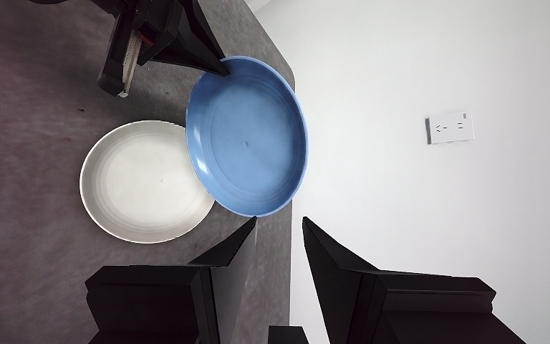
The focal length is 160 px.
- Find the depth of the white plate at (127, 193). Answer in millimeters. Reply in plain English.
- In this image, the depth of the white plate at (127, 193) is roughly 247 mm.
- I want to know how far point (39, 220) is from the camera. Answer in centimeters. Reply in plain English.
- From the lens, point (39, 220) is about 18.5 cm away.
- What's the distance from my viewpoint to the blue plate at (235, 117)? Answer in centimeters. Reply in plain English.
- The camera sees the blue plate at (235, 117) at a depth of 22.4 cm.
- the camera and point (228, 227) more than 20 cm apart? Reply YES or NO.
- YES
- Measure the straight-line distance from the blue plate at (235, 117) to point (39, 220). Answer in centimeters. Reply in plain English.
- The Euclidean distance from the blue plate at (235, 117) to point (39, 220) measures 25.3 cm.
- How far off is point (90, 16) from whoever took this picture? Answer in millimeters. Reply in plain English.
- Point (90, 16) lies at roughly 225 mm from the camera.
